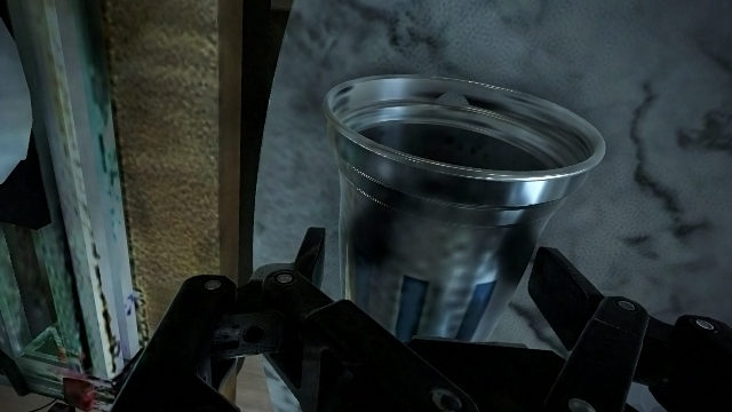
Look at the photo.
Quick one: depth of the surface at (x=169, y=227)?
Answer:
10.8 inches
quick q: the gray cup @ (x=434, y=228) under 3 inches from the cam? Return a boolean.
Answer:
False
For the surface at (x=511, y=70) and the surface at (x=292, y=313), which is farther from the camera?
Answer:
The surface at (x=511, y=70)
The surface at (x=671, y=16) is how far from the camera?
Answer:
6.2 inches
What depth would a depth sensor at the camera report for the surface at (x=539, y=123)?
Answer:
6.5 inches
